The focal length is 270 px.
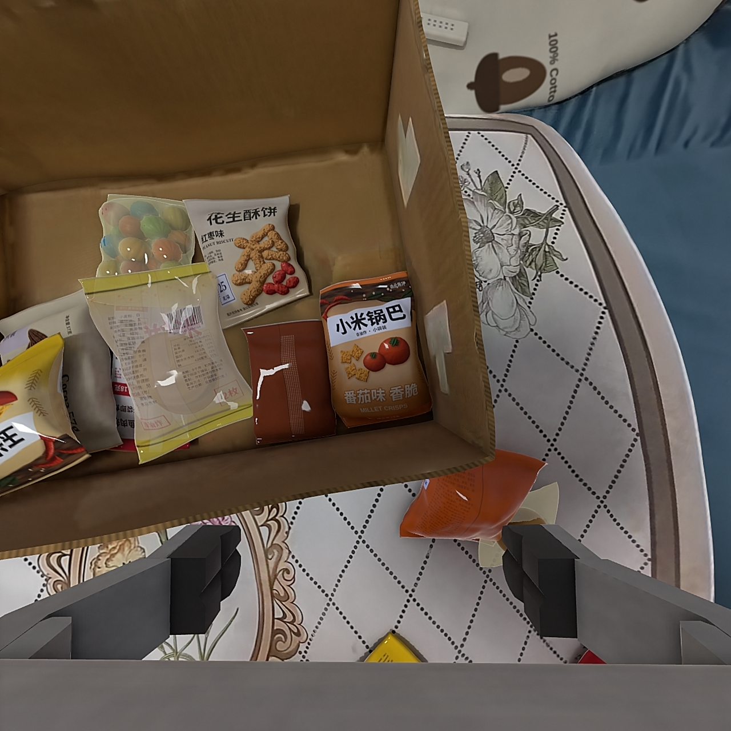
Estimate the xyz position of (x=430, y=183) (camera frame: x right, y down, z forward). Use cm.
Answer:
(3.7, -10.2, 15.0)

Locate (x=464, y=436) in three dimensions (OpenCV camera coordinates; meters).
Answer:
(0.054, 0.038, 0.146)

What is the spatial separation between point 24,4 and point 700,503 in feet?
1.729

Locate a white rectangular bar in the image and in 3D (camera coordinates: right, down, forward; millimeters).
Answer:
(435, 29), at (149, -714, 569)

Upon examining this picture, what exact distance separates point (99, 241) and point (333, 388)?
0.234m

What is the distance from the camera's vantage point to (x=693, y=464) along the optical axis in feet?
0.707

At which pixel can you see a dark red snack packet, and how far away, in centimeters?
(278, 370), 20.2 centimeters

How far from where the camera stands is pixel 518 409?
0.223 metres

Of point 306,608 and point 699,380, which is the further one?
point 699,380

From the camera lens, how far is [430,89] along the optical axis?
0.130 meters

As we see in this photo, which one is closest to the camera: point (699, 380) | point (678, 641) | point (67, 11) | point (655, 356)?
point (678, 641)

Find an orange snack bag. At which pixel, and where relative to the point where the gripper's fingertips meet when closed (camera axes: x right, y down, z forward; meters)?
(350, 318), offset (-0.012, -0.089, 0.115)

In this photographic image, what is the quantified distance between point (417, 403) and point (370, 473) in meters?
0.092

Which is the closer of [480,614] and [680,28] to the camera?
[480,614]

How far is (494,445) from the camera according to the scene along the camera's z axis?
115mm

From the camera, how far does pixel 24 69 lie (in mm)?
153

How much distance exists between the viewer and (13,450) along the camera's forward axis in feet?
0.520

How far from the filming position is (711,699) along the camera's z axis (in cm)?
2.7

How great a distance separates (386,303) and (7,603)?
399mm

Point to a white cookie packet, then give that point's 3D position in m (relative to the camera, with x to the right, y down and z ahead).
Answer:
(257, 283), at (-0.082, -0.062, 0.204)

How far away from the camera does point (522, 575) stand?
0.232 feet

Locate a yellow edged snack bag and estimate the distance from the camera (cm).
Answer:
(180, 389), 17.5 cm
